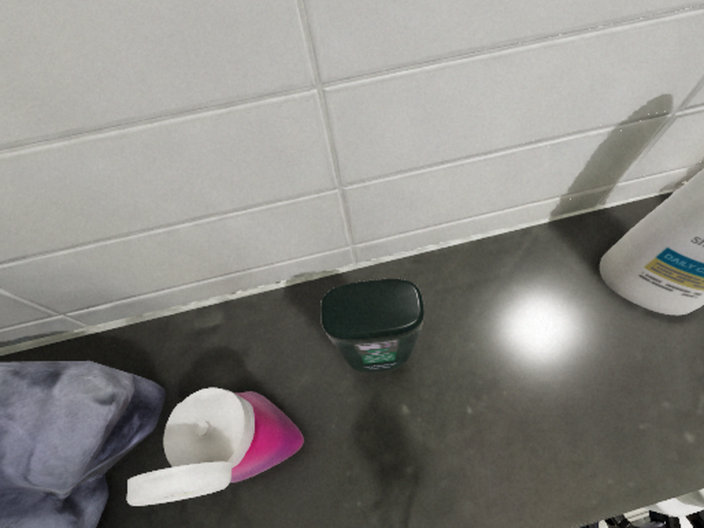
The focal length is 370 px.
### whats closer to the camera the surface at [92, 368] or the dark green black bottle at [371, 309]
dark green black bottle at [371, 309]

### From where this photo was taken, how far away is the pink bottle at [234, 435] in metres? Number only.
0.185

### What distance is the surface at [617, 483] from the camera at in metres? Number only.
0.237

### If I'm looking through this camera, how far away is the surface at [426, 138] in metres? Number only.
0.205

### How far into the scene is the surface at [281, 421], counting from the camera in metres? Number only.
0.240

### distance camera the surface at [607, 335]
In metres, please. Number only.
0.277

